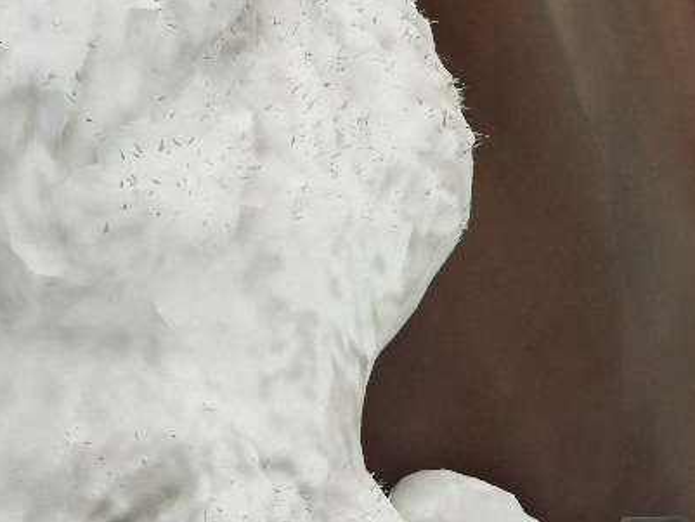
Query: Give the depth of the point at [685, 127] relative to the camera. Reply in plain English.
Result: Maybe 36.5 cm.
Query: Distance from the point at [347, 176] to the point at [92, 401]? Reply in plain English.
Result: approx 4.1 cm
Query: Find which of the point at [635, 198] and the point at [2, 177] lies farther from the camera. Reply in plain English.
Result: the point at [635, 198]
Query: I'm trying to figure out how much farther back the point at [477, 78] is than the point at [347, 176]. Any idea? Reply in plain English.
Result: It's 9.2 cm farther away.
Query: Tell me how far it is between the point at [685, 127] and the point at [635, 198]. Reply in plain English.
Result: Around 3.7 cm, point to point.
